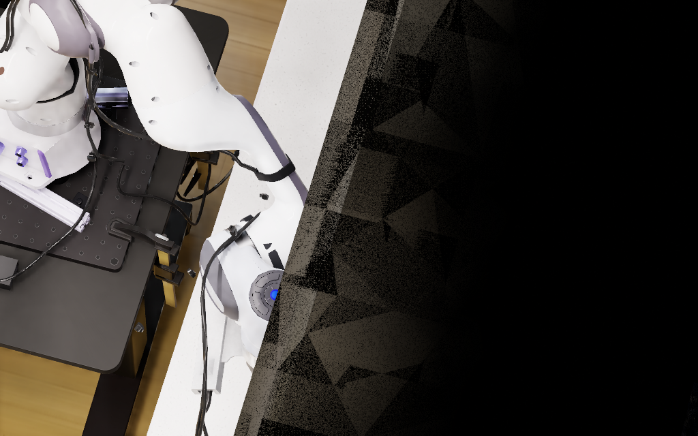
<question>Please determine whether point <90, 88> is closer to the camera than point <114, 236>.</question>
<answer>yes</answer>
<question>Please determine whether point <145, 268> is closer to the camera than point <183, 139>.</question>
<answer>no</answer>
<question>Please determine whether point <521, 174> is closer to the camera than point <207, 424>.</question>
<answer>yes</answer>
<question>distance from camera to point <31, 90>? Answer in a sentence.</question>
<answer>Point <31, 90> has a depth from the camera of 3.86 m.</answer>
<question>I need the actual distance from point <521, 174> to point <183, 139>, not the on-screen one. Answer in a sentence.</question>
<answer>Taking depth into account, point <521, 174> and point <183, 139> are 1.38 m apart.</answer>
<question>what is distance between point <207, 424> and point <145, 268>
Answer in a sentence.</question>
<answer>The distance of point <207, 424> from point <145, 268> is about 0.29 m.</answer>
